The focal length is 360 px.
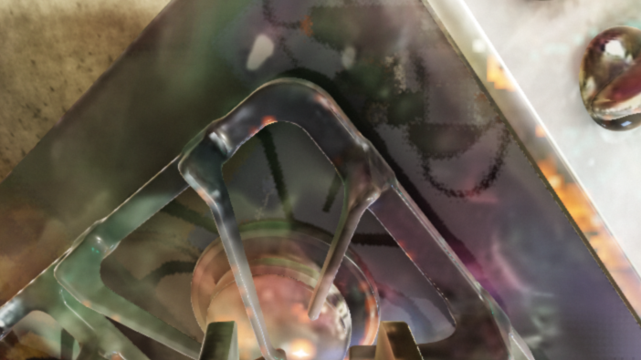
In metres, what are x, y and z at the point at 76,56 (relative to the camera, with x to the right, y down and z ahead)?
(-0.139, -0.070, 0.189)

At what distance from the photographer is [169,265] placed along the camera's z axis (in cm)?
24.1

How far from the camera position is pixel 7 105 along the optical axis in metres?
0.205

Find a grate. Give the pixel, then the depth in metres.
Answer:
(490, 354), 0.181 metres

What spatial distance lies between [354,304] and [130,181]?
15.9 cm

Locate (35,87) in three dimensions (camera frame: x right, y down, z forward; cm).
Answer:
(-17.2, -5.5, 19.9)

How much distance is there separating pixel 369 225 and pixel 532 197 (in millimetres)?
85

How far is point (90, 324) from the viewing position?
0.770 feet

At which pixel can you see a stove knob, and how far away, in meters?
[625,61], 0.179 meters

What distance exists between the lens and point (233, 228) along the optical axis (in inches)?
6.48

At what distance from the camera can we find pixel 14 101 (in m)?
0.203

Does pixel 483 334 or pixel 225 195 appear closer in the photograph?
pixel 225 195

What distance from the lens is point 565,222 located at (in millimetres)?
207

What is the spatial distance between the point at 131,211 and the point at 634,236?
262 millimetres

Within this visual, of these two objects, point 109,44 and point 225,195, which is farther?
point 109,44

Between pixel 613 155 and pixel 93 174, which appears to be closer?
pixel 613 155

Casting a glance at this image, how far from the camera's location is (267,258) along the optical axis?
0.712 ft

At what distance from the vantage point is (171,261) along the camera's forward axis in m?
0.240

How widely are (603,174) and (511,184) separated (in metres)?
0.040
